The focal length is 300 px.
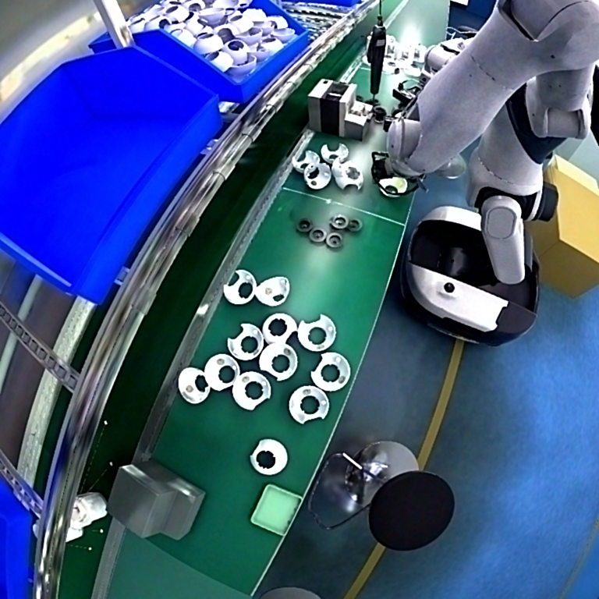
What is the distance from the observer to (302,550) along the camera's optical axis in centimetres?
113.0

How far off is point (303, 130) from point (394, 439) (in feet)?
4.516

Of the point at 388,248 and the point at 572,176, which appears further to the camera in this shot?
the point at 572,176

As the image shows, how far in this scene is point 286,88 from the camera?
0.627 metres

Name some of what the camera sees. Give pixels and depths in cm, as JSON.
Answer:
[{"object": "blue tray", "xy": [65, 159], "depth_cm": 57.3}, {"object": "screw feeder machine", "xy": [349, 113], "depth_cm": 77.4}, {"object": "housing", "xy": [279, 449], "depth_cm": 53.9}, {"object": "grey box", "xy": [158, 488], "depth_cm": 44.5}, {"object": "low tray", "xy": [280, 515], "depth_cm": 50.4}]

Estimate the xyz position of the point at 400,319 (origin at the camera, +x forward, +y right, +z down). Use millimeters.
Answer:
(1499, 527, 104)

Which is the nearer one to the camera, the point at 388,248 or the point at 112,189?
the point at 112,189

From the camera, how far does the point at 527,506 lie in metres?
1.048

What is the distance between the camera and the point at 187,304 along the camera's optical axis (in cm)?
68.9

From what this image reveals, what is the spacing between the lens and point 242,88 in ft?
1.753

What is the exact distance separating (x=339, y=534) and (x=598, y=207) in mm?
2469

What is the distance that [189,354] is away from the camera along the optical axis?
64.0 cm

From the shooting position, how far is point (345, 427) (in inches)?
52.84

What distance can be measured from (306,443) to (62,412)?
0.683 m

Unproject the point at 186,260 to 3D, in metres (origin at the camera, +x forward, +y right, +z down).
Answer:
(0.731, -0.291, -0.100)

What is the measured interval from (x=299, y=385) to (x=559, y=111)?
0.731 m

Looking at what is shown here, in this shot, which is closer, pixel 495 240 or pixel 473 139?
pixel 473 139

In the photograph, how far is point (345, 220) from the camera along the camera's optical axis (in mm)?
704
